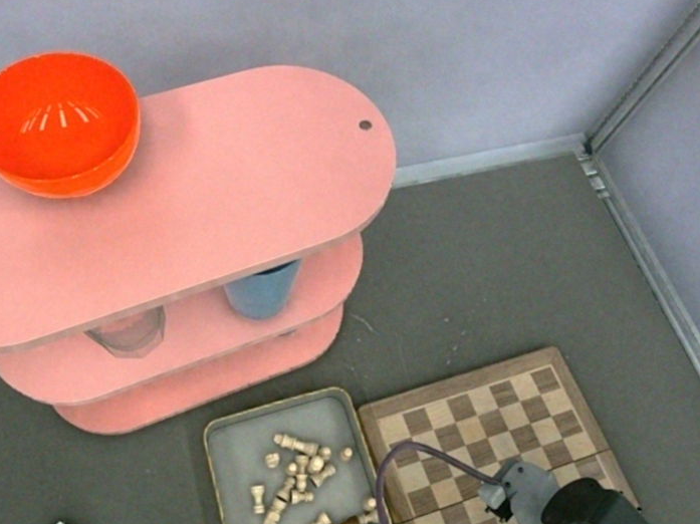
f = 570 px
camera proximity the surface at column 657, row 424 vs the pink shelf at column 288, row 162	the pink shelf at column 288, row 162
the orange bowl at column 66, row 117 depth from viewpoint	43 centimetres
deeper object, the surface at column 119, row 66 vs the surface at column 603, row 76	the surface at column 603, row 76
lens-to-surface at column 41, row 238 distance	40 centimetres
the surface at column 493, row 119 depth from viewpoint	90 centimetres
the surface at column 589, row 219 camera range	93 centimetres
